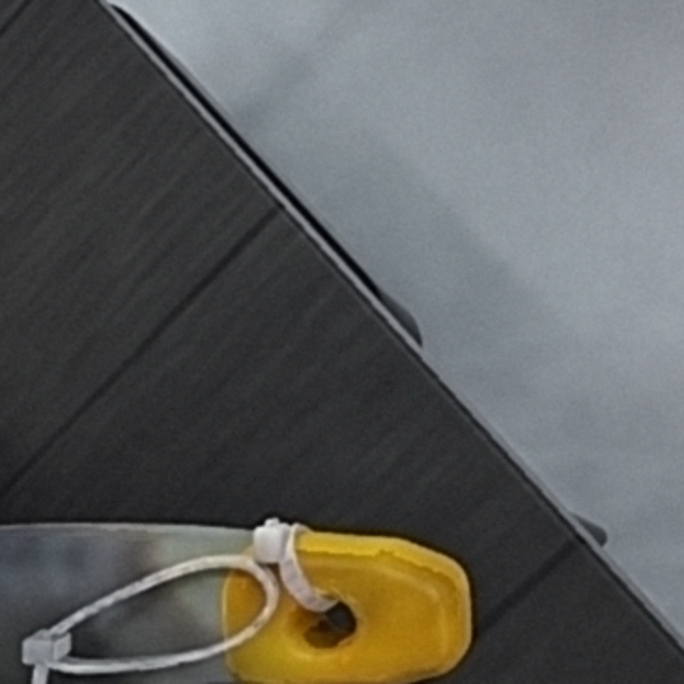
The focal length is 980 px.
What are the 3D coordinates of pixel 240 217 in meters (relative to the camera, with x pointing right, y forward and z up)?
(-0.019, 0.185, 0.023)

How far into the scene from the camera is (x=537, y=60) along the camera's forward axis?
1124mm

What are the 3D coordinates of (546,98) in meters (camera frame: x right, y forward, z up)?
(0.227, 1.108, 0.268)

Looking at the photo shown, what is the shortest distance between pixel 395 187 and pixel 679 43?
34.0 centimetres

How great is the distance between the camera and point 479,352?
3.494 feet

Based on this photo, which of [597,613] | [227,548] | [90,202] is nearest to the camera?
[227,548]

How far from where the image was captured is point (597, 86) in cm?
108.8

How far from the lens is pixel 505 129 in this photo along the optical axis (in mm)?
1118

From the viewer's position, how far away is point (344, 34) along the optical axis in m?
1.234

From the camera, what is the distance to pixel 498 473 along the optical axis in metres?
0.154

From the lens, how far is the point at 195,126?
19.4 centimetres

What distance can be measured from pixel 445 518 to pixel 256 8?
48.50 inches

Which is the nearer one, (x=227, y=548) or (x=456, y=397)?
(x=227, y=548)

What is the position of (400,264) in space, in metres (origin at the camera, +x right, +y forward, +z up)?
(0.068, 1.128, 0.087)

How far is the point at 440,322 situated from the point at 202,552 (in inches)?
38.68

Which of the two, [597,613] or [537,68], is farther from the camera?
[537,68]

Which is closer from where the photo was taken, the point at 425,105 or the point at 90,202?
the point at 90,202

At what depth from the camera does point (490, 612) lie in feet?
0.488

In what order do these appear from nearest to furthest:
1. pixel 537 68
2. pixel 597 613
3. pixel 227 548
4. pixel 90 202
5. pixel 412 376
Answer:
pixel 227 548 < pixel 597 613 < pixel 412 376 < pixel 90 202 < pixel 537 68

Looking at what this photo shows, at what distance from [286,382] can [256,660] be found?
67mm

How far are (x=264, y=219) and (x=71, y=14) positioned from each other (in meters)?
0.069

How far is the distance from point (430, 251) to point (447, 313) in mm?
76

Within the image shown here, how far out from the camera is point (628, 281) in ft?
3.345
